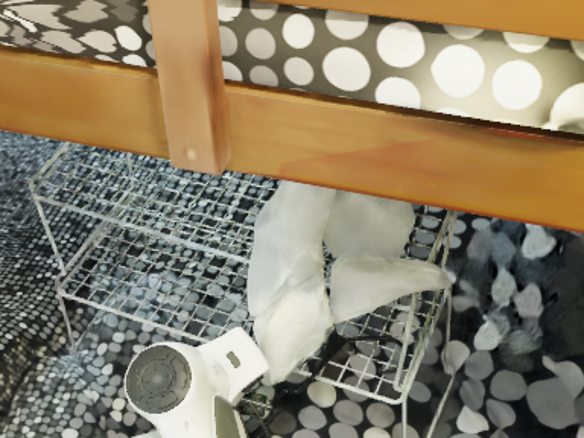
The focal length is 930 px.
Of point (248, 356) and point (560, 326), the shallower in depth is point (248, 356).
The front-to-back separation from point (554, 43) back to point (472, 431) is 69.7 cm.
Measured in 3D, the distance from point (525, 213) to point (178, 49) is 32.4 cm.
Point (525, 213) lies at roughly 80.6 cm from the camera.
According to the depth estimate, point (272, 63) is 77.2 cm from the camera.
